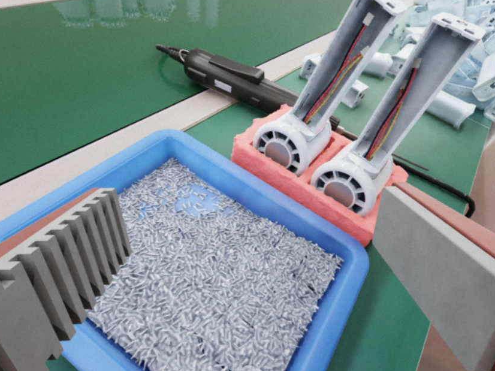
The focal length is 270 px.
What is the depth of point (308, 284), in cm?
20.7
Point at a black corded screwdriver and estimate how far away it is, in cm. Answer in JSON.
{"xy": [249, 93], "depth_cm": 32.4}
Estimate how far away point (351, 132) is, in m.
0.360
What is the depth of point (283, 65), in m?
0.432
